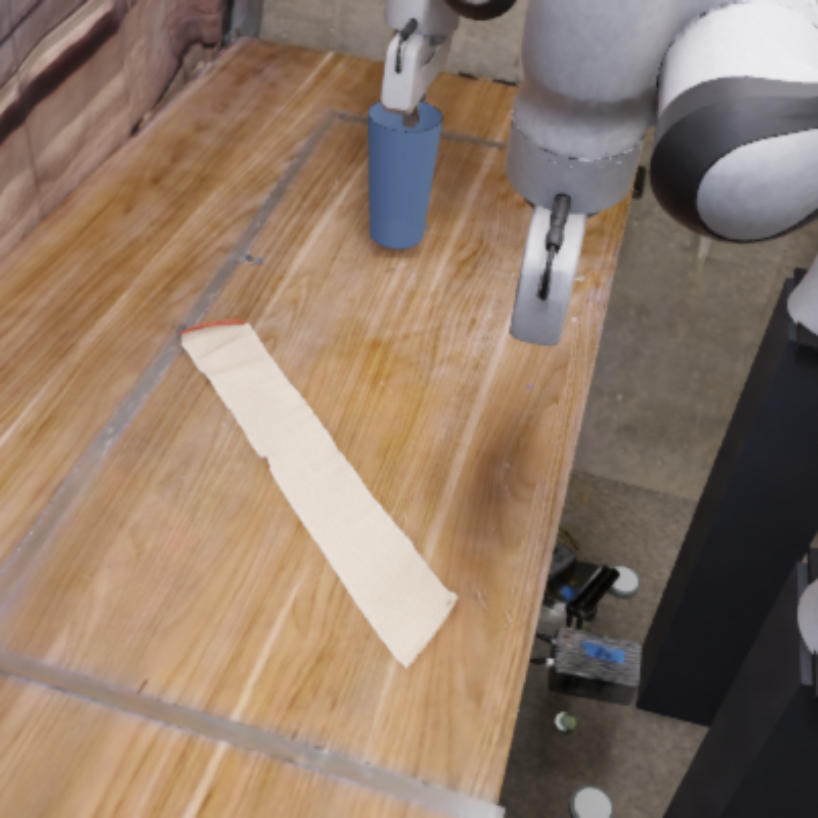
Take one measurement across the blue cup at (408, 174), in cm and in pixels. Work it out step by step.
Physical span ≈ 7.9 cm
Endpoints: (368, 174), (433, 174)
Span in the image = 433 - 368 = 65 px
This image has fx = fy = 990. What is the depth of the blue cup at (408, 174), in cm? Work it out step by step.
Depth = focal length × physical span / span in the image = 990 × 7.9 / 65 = 120.3 cm
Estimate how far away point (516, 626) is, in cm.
87.9
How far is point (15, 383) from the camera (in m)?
1.070
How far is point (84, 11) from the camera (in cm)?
126.9
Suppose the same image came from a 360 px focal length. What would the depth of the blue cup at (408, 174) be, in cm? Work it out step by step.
Depth = focal length × physical span / span in the image = 360 × 7.9 / 65 = 43.8 cm
